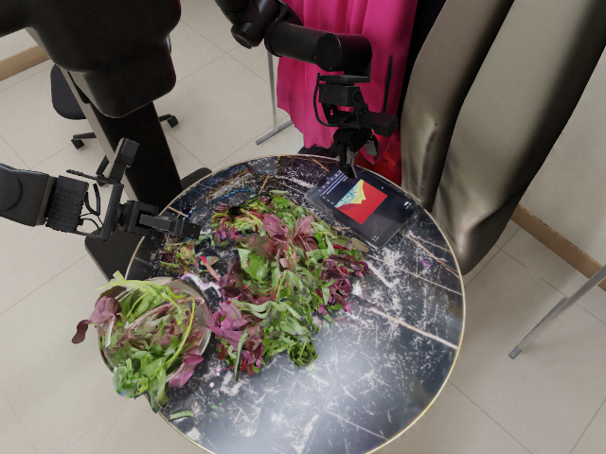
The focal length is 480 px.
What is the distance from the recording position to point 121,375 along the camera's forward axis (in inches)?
36.21

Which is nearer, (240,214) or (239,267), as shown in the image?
(239,267)

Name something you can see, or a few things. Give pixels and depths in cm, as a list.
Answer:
- black tablet (374,225): 118.6 cm
- salad greens (155,364): 94.9 cm

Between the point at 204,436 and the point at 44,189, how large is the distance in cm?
54.7

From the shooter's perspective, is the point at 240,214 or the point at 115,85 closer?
the point at 115,85

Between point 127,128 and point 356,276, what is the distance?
0.710m

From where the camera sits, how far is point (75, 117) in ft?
6.236

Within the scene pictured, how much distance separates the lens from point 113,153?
52.33 inches

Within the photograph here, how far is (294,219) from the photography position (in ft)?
3.730

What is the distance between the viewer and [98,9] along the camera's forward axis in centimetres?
79.1

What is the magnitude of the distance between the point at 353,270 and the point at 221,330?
0.332 metres

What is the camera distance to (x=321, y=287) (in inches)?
41.48

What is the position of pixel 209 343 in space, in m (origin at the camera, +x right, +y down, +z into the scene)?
(-0.200, 0.251, 1.036)

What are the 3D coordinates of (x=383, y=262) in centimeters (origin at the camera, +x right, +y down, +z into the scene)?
(18.9, 8.4, 114.0)

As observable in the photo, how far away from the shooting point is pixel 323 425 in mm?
945

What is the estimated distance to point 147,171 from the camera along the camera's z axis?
1.419 metres

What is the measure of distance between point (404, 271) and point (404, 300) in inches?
2.85

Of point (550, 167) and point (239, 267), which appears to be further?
point (550, 167)
